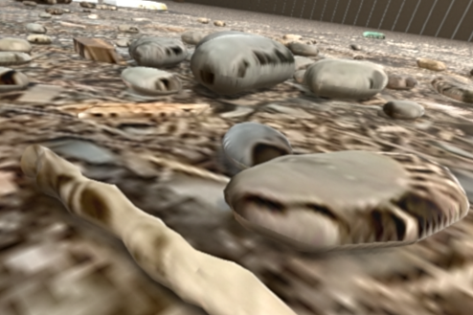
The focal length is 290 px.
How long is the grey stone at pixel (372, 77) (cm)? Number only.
8.2

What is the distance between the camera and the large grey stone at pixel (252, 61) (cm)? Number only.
21.9

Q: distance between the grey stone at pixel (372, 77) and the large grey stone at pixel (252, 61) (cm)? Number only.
12.5

